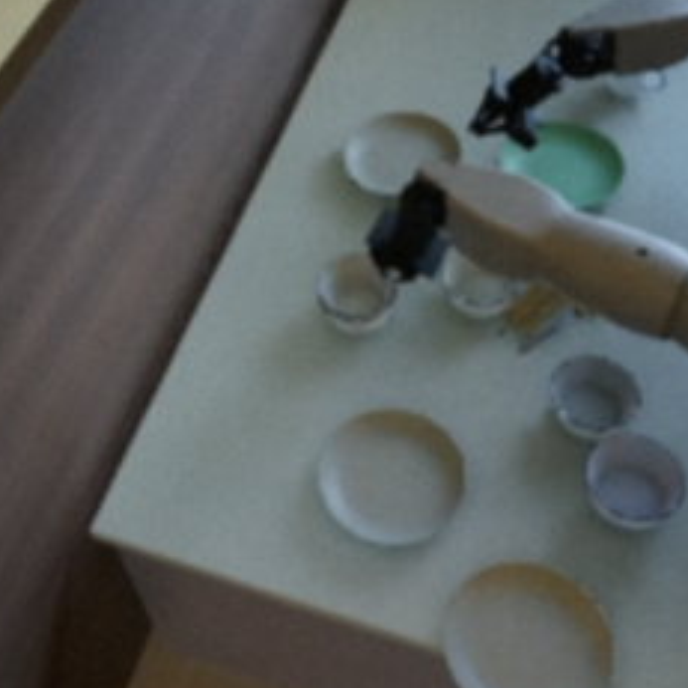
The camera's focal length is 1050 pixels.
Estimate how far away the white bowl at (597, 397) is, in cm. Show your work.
Real size ~ 11.3 cm
Edges: (561, 363), (623, 425)
Size in pixels = sqrt((623 - 561)**2 + (425 - 363)**2) = 88 px
Distance from the camera = focal length * real size / size in pixels = 1050 * 11.3 / 88 = 134.8 cm
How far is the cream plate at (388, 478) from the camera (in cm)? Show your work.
Real size ~ 19.5 cm
Edges: (316, 476), (466, 476)
Size in pixels = 466 - 316 = 150 px
Distance from the camera = focal length * real size / size in pixels = 1050 * 19.5 / 150 = 136.5 cm
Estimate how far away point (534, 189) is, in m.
1.21
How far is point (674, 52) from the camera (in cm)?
150.6
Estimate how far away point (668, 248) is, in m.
1.12
